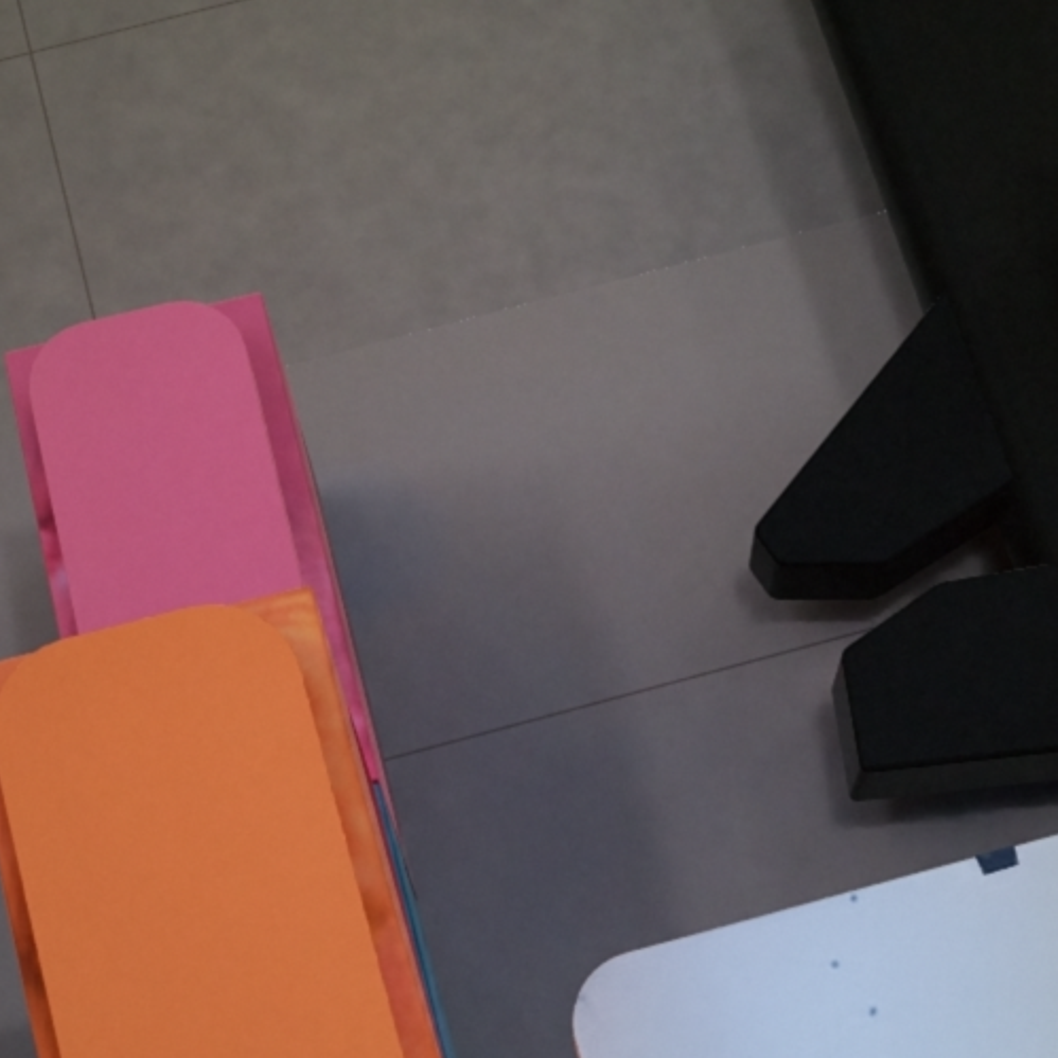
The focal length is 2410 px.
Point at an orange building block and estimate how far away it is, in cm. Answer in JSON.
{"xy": [247, 900], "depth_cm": 93.5}
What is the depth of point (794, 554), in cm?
153.3
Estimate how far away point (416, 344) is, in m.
1.705
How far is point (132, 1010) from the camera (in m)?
0.920
